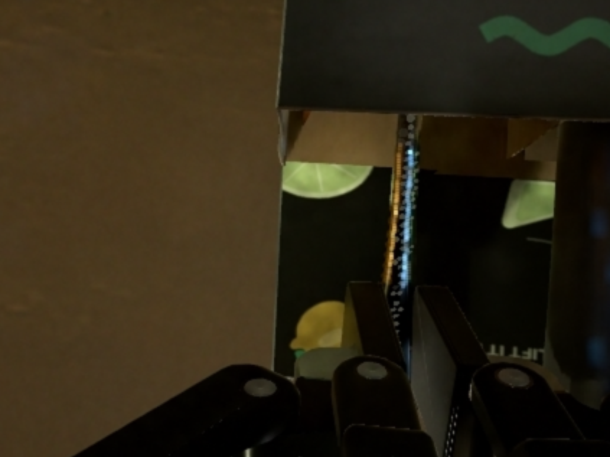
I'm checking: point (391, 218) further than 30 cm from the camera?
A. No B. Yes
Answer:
A.
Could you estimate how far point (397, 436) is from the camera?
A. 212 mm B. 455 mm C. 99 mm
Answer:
C.
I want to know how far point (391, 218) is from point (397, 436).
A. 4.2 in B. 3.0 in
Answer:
B.
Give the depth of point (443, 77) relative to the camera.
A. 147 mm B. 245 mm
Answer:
A.
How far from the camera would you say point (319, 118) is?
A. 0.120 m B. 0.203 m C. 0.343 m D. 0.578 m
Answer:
B.
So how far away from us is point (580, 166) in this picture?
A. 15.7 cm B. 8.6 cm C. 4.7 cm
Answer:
A.
